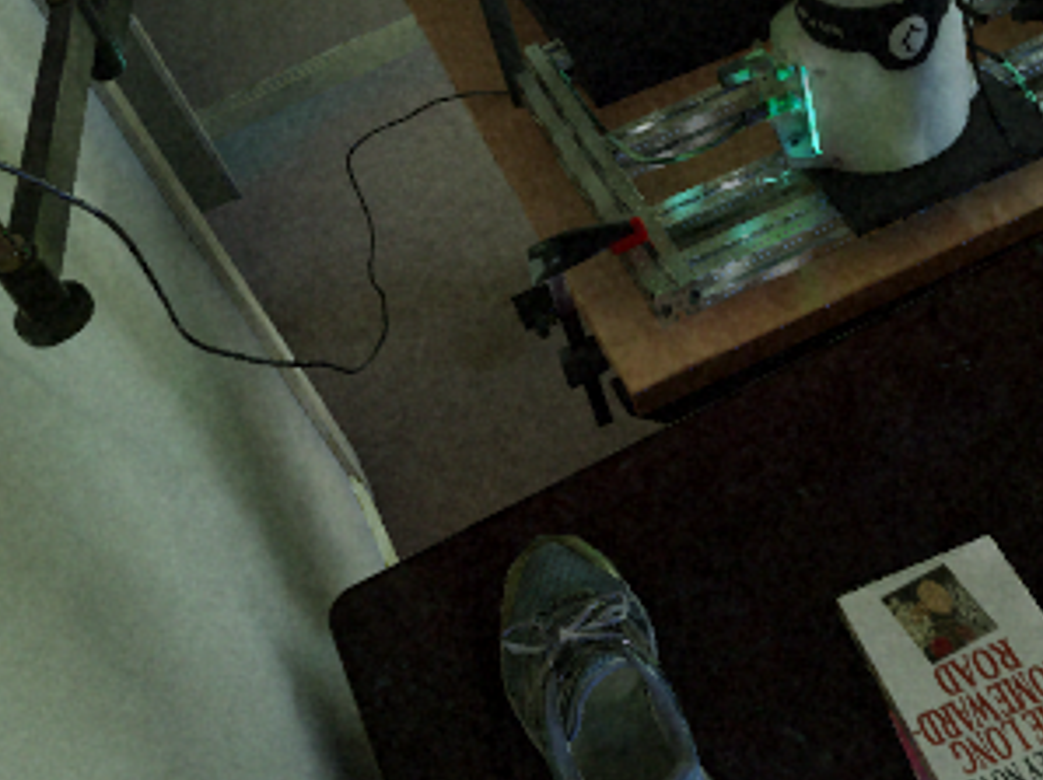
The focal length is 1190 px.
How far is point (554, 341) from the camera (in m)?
2.12
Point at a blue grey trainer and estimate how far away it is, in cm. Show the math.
Location: (565, 652)
Edges: (539, 751), (675, 693)
Size in the image = sqrt((675 - 539)^2 + (751 - 693)^2) = 148 px
Physical size: about 8.8 cm
Distance from the camera = focal length * physical size / size in the image = 1190 * 8.8 / 148 = 70.8 cm
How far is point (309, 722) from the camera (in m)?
0.86
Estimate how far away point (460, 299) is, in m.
2.23
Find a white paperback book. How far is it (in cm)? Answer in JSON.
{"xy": [1009, 778], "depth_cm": 65.8}
